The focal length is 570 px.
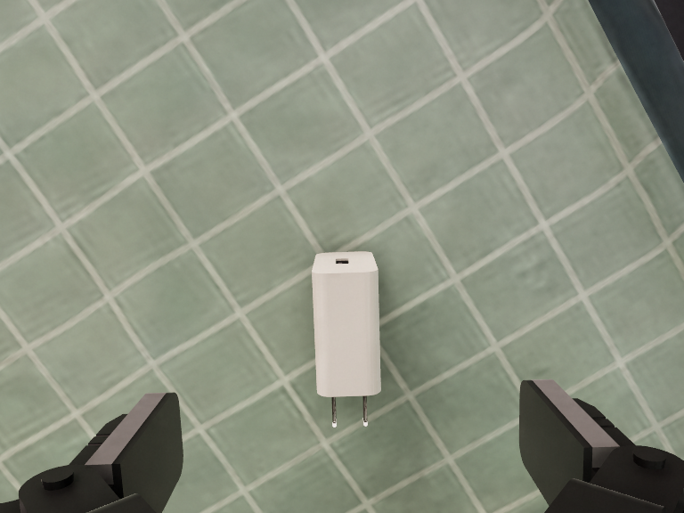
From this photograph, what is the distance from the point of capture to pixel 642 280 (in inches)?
10.58

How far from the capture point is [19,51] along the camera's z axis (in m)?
0.250

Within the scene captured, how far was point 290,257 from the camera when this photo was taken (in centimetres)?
26.6

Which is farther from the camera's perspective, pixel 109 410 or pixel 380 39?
pixel 109 410

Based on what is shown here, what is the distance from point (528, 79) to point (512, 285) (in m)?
0.093

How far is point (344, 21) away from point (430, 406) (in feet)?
0.600

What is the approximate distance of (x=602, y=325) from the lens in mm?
272

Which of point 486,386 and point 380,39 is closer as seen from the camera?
point 380,39

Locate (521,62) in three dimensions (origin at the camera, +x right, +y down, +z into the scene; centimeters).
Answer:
(7.9, -8.6, 25.2)

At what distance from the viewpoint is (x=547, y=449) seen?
124 millimetres

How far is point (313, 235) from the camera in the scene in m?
0.264

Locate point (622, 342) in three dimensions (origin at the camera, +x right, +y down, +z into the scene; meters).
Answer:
(0.135, 0.041, 0.274)

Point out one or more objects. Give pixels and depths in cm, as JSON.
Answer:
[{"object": "white charger", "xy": [354, 367], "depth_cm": 22.1}]

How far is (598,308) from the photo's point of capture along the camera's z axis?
27.1cm

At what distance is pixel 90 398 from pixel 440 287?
17.7cm

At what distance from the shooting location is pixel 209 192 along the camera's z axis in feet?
0.856

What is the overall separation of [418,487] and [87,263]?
19.4 centimetres
